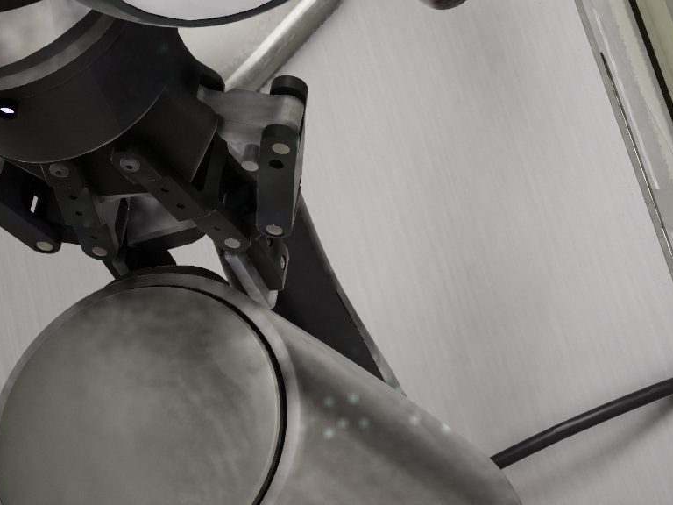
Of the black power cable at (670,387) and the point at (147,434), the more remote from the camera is the black power cable at (670,387).
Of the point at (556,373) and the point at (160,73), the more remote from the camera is the point at (556,373).
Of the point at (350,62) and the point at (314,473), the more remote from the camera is the point at (350,62).
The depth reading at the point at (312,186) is 125.3 centimeters.
